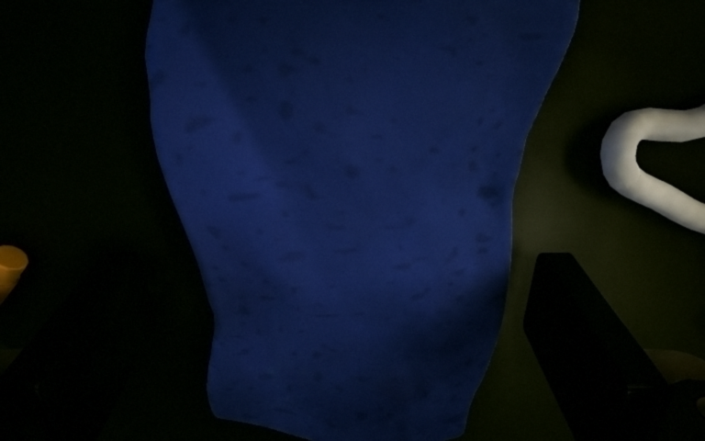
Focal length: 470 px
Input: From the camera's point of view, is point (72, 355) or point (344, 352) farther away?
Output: point (344, 352)
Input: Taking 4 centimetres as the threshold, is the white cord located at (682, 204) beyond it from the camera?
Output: yes
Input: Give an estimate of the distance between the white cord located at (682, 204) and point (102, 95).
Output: approx. 11.9 centimetres
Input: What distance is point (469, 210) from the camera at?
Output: approx. 9.1 centimetres
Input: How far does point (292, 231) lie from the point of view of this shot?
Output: approx. 8.6 centimetres
